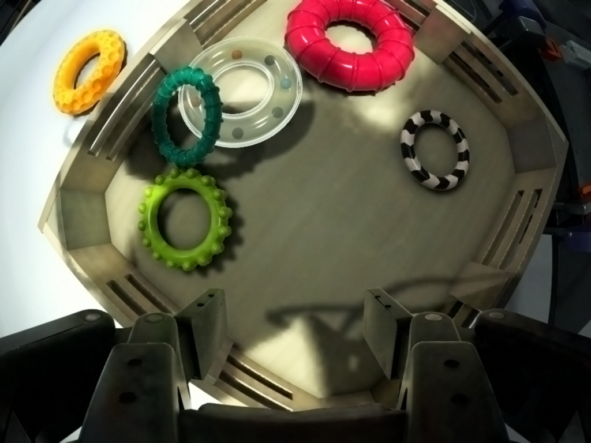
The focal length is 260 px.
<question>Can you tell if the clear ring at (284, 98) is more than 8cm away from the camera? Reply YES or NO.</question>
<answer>YES</answer>
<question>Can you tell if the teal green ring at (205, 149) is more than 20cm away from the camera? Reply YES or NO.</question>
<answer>NO</answer>
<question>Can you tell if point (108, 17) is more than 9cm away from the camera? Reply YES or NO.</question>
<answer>YES</answer>
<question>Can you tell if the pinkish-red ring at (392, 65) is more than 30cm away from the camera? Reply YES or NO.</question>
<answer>NO</answer>
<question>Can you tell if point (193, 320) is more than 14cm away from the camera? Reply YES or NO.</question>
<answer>NO</answer>
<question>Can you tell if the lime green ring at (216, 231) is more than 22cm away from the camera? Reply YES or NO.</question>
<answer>NO</answer>
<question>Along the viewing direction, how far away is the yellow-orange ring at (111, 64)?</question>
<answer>Roughly 14.5cm</answer>
